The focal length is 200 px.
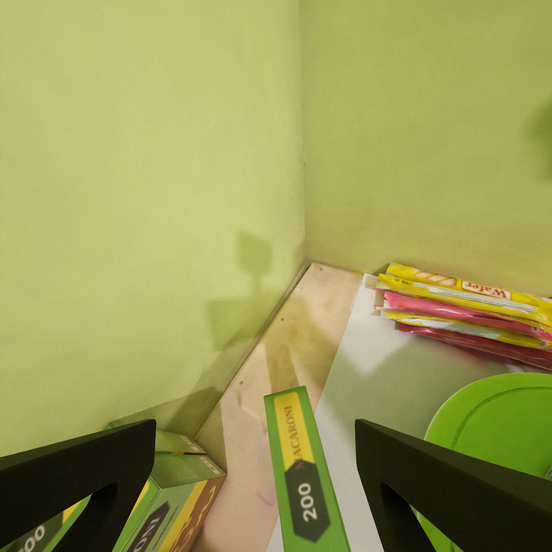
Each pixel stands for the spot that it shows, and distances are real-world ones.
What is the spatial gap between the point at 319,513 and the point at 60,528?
16.9 cm

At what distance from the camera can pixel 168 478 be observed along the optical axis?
15.2 cm

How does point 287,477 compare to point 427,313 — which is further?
point 427,313

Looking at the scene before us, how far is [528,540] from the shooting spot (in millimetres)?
20

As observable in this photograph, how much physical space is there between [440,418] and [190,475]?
0.247m

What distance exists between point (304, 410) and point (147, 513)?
4.76 inches

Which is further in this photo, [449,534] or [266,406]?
[266,406]

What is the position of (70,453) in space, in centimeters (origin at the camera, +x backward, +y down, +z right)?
(-3.6, 3.3, -3.8)

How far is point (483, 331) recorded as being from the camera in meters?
0.283

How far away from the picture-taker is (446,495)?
29mm

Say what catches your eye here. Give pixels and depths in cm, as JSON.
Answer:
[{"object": "pink wrapped wafer", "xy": [546, 361], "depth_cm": 25.8}, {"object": "yellow wrapped wafer", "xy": [459, 327], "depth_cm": 29.3}]

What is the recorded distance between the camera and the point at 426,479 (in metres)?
0.033

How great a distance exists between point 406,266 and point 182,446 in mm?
424

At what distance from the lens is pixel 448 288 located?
30.2cm

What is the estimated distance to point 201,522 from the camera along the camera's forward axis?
0.211 metres

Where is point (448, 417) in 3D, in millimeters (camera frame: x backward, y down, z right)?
(-197, 142, 173)

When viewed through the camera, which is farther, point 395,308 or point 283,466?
point 395,308

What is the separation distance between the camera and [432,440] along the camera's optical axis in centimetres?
18.8
